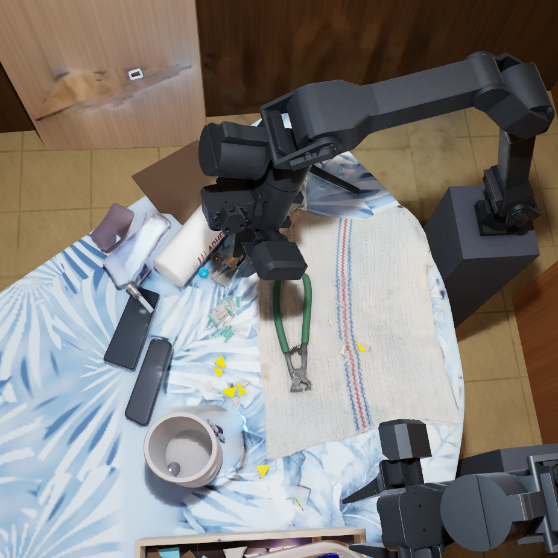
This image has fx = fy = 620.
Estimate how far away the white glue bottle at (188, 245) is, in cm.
94.6
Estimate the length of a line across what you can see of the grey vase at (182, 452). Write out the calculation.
Real size ≈ 8.6 cm
Opposite edges: (173, 482), (195, 414)
Size in pixels = sqrt((195 - 173)^2 + (482 - 414)^2) = 71 px
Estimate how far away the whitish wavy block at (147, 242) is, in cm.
100.6
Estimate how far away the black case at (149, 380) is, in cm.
91.2
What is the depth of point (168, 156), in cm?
106.3
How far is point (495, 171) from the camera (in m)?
0.945
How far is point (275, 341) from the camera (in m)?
0.981
